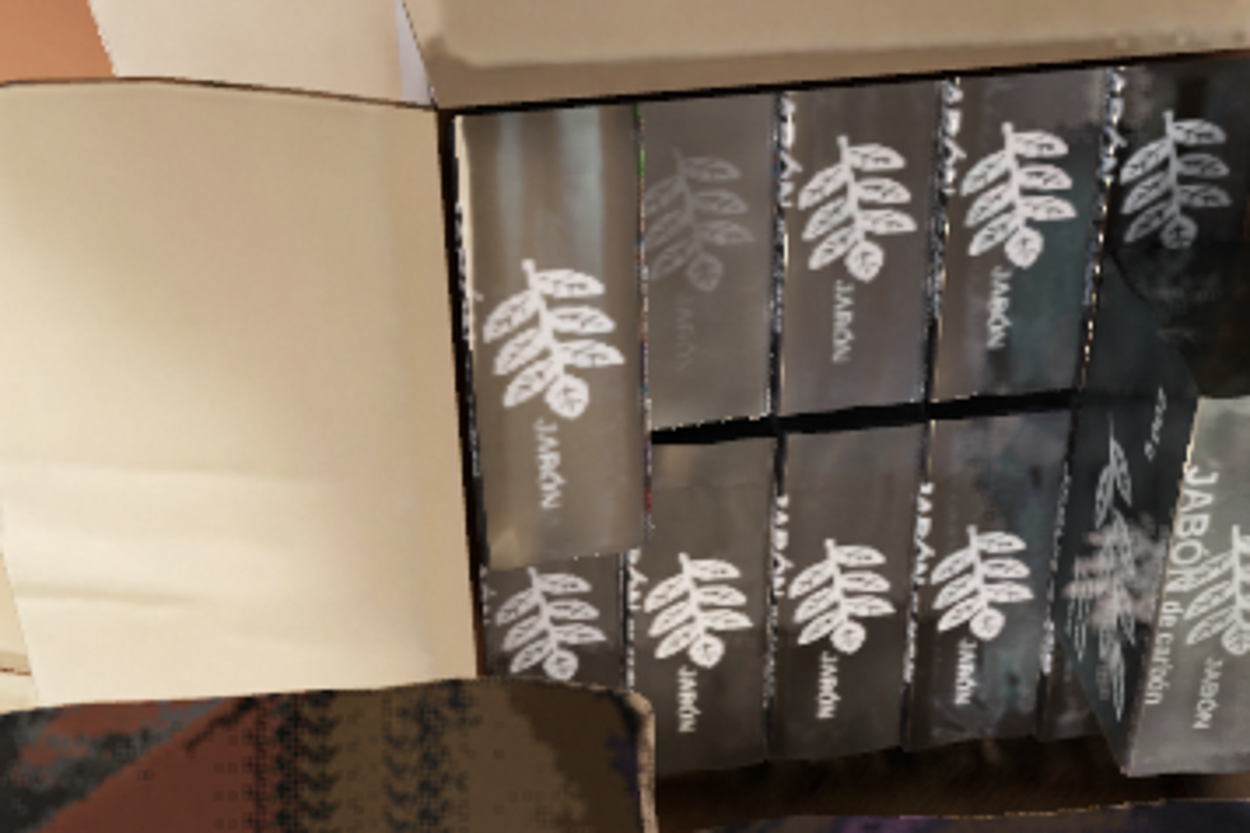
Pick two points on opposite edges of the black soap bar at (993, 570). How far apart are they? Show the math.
Actual size ≈ 3.5 cm
Opposite edges: (914, 565), (1050, 575)
Size in the image = sqrt((1050 - 914)^2 + (575 - 565)^2) = 136 px
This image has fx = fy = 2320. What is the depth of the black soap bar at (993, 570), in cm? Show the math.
Depth = focal length * actual size / size in the image = 2320 * 3.5 / 136 = 59.7 cm
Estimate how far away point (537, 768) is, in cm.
11.1
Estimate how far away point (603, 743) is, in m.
0.11
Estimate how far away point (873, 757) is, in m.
0.62
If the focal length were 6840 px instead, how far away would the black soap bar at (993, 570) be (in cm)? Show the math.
Depth = focal length * actual size / size in the image = 6840 * 3.5 / 136 = 176.0 cm
